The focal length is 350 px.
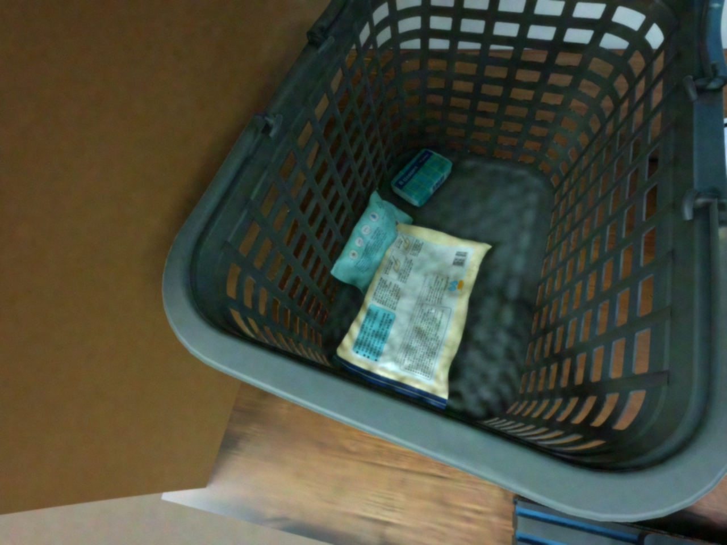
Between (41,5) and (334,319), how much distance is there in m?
0.356

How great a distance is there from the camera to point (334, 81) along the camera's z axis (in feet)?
2.174

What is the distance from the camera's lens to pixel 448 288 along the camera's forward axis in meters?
0.419

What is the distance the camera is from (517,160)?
1.636 feet

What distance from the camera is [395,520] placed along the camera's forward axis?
375 mm

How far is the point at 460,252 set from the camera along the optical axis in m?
0.437

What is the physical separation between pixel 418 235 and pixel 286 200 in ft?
0.687

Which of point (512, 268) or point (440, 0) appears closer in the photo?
point (512, 268)

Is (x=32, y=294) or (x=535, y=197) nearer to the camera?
(x=32, y=294)

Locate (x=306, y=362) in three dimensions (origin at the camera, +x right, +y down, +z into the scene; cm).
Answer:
(-3.0, 4.7, 18.6)

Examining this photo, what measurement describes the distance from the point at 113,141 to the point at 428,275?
1.091 ft

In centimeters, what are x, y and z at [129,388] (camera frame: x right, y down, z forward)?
(-19.7, 9.8, 29.7)

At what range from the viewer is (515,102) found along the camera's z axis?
1.414 ft

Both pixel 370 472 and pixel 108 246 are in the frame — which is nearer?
pixel 108 246

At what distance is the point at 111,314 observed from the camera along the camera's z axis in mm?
273

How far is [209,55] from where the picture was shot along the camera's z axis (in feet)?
1.117

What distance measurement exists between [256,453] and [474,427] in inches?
13.75
